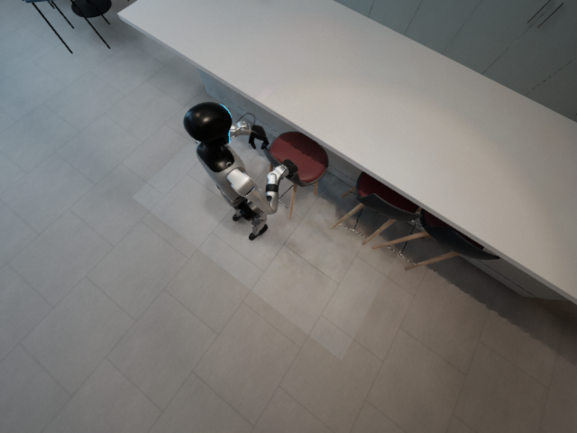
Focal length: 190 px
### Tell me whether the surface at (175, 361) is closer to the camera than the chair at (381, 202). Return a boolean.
False

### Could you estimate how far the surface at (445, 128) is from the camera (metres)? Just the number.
1.14

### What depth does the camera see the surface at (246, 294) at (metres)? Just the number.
1.64

